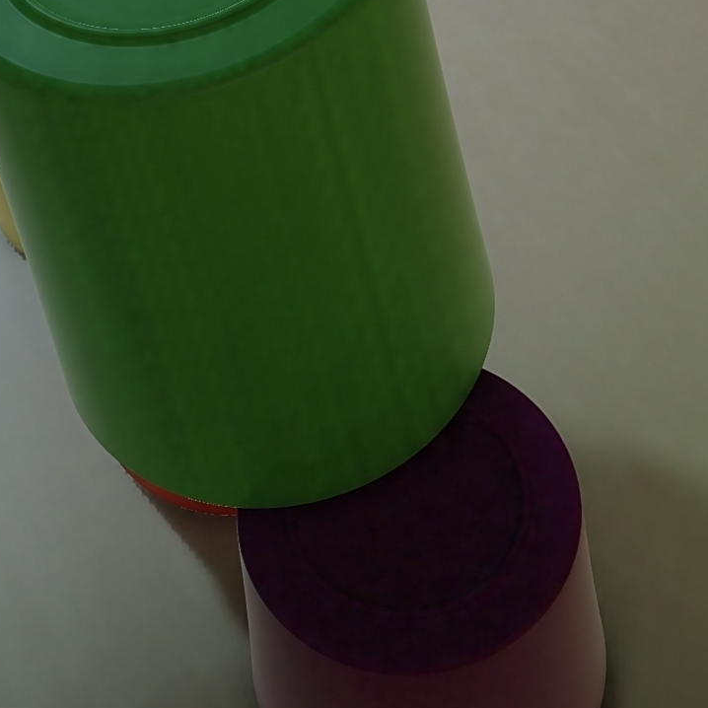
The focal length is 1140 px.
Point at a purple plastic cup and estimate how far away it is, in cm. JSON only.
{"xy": [419, 657], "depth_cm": 16.2}
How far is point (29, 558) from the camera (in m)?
0.268
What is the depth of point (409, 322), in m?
0.156
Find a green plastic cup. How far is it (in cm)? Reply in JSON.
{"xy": [172, 143], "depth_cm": 11.8}
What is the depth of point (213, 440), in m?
0.162
